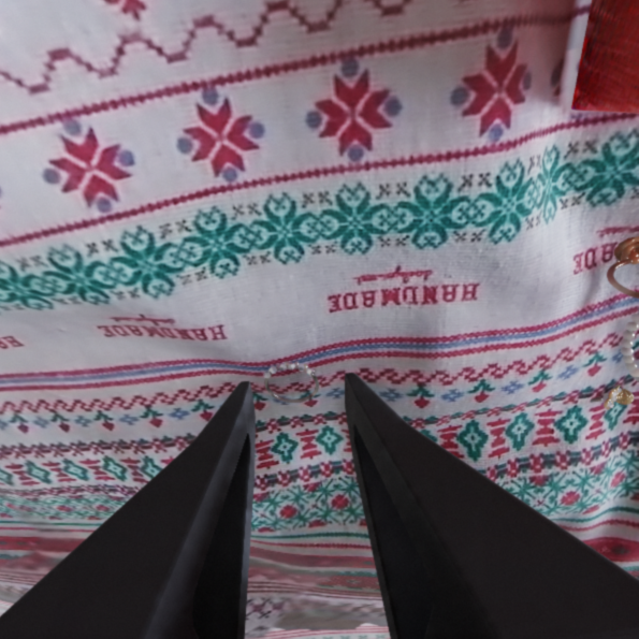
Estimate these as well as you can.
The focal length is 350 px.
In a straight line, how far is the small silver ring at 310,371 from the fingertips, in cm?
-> 0.8 cm.
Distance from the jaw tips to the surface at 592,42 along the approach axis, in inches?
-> 0.3 in.
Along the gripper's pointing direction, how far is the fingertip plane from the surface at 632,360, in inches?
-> 0.2 in.
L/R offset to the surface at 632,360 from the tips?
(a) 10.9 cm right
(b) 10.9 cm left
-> (a)
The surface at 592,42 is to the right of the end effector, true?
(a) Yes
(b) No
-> (a)
